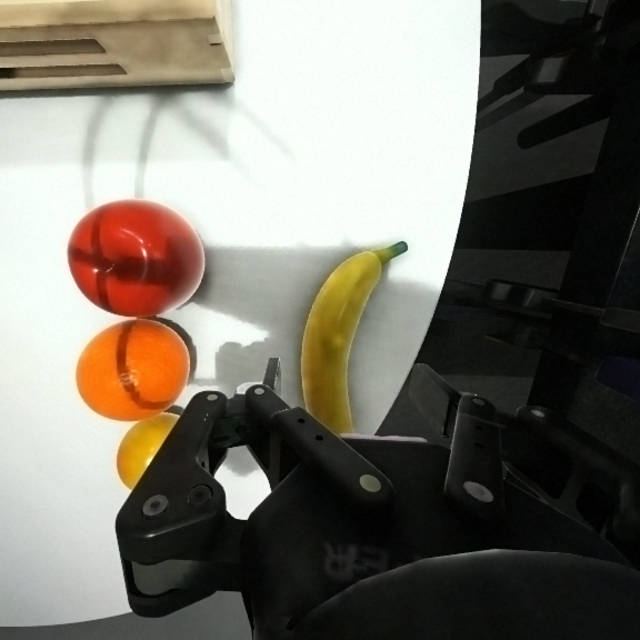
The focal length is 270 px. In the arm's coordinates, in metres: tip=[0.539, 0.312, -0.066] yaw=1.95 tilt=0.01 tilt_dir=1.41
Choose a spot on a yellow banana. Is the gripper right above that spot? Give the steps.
Yellow banana: at (353, 293)
Where the gripper would land: (336, 354)
Gap right in the image ≈ 0.008 m
Gap up in the image ≈ 0.042 m
Image right, in the arm's axes = (cos(yaw), sin(yaw)) = (cos(1.95), sin(1.95)) = (-0.370, 0.929)
Image up, in the arm's axes = (-sin(yaw), cos(yaw)) = (-0.929, -0.370)
Move = gap right × image right + gap up × image up = 0.008 × (-0.370, 0.929) + 0.042 × (-0.929, -0.370) = (-0.042, -0.008) m
New position = tip + move = (0.539, 0.312) + (-0.042, -0.008) = (0.497, 0.304) m
Length of the move = √((-0.042)² + (-0.008)²) = 0.043 m
Lined up (within 0.02 m)? 0.043 ≥ 0.02, so no
